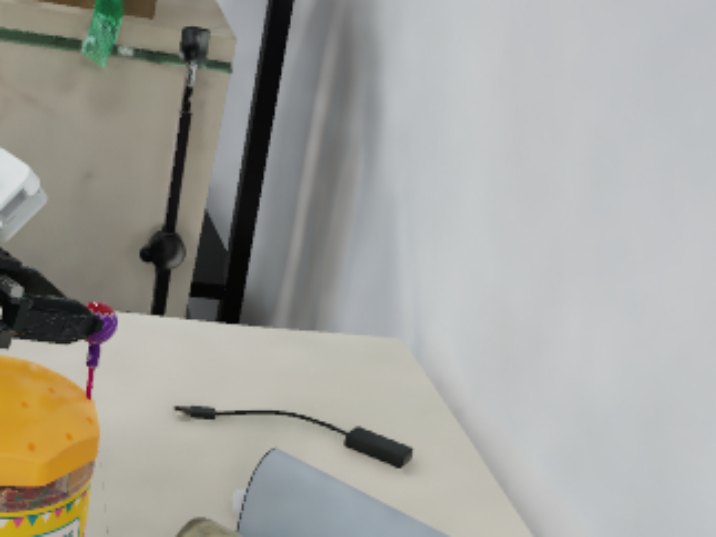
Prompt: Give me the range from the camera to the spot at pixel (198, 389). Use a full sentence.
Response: In this image, the depth of the spot at pixel (198, 389) is roughly 1.42 m.

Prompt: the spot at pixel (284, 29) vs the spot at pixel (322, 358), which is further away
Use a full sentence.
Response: In terms of distance to the camera, between the spot at pixel (284, 29) and the spot at pixel (322, 358) the larger belongs to the spot at pixel (284, 29).

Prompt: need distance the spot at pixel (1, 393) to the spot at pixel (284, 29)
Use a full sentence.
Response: Measured in 3D, the distance from the spot at pixel (1, 393) to the spot at pixel (284, 29) is 1.53 m.

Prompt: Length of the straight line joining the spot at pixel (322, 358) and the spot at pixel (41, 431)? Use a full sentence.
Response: In the real scene, the spot at pixel (322, 358) and the spot at pixel (41, 431) are separated by 0.74 m, point to point.

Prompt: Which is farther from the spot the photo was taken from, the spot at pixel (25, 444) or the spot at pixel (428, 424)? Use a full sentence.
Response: Comparing the spot at pixel (428, 424) and the spot at pixel (25, 444), the more distant object is the spot at pixel (428, 424).

